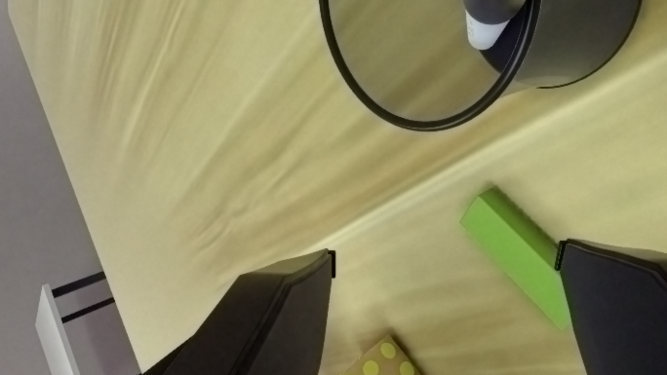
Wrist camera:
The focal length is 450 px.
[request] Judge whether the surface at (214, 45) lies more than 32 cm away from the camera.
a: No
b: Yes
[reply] b
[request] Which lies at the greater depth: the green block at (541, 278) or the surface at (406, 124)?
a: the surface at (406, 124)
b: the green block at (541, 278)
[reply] b
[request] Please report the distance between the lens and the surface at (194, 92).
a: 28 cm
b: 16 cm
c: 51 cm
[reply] c
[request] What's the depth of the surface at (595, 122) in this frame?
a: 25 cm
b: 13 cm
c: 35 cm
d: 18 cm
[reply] d
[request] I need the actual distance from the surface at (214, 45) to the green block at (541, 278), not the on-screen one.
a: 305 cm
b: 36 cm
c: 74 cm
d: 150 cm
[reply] b
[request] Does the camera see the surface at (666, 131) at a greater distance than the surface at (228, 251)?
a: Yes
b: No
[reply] b
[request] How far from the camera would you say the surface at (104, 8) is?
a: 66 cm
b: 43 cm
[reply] a
